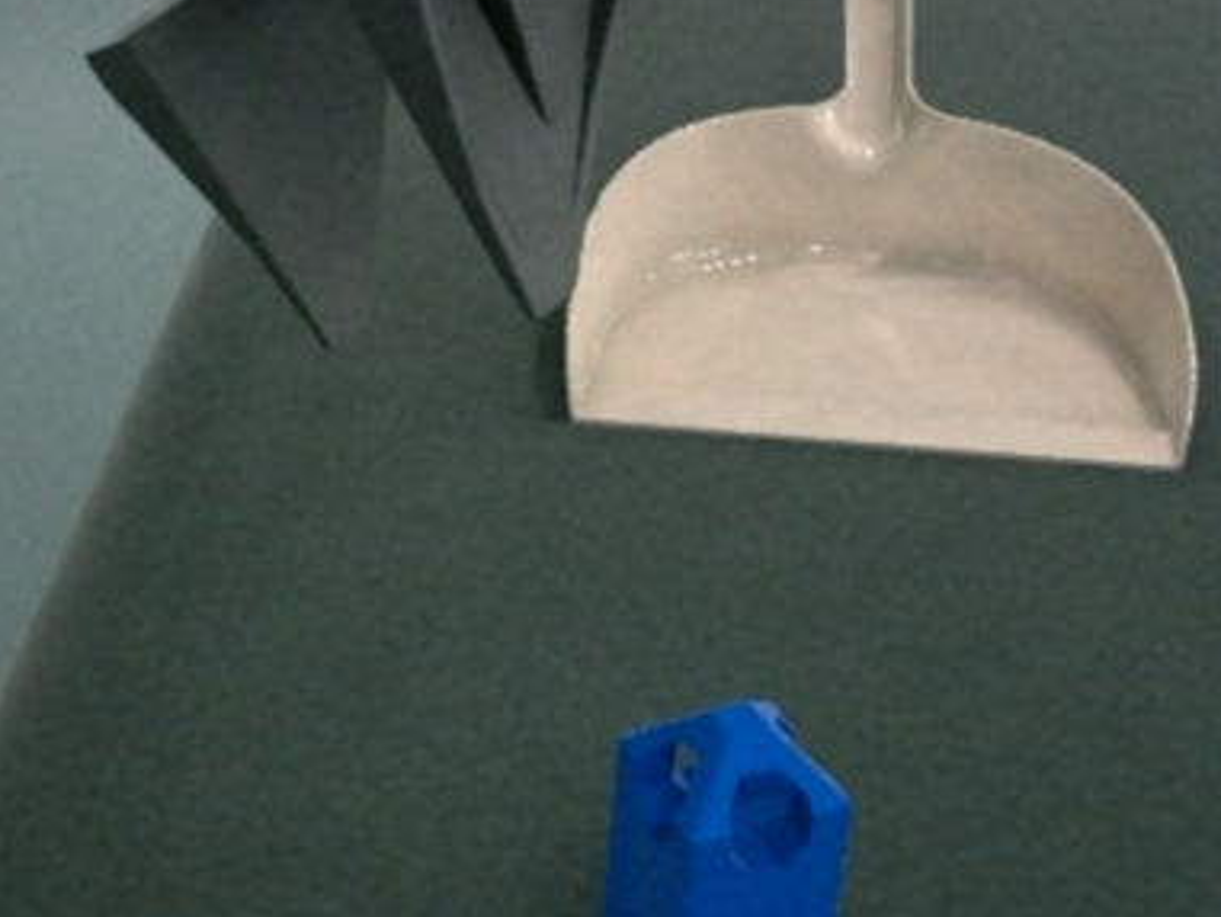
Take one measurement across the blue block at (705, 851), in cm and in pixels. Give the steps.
Actual size: about 6.2 cm
Opposite edges: (609, 844), (842, 863)
Apparent size = sqrt((842 - 609)^2 + (863 - 844)^2) = 234 px
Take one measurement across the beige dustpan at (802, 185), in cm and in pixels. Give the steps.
Actual size: about 20.7 cm
Opposite edges: (619, 171), (1143, 213)
Apparent size = sqrt((1143 - 619)^2 + (213 - 171)^2) = 526 px
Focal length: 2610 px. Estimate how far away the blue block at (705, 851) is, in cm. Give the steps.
Distance from the camera = focal length * actual size / apparent size = 2610 * 6.2 / 234 = 69.2 cm
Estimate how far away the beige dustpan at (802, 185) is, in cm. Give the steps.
Distance from the camera = focal length * actual size / apparent size = 2610 * 20.7 / 526 = 102.7 cm
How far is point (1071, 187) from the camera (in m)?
1.048
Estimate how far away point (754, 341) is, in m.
1.017
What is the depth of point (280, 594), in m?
0.858
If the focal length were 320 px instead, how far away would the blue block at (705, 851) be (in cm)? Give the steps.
Distance from the camera = focal length * actual size / apparent size = 320 * 6.2 / 234 = 8.5 cm
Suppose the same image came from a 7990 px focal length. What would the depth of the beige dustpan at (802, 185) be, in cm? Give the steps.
Distance from the camera = focal length * actual size / apparent size = 7990 * 20.7 / 526 = 314.4 cm
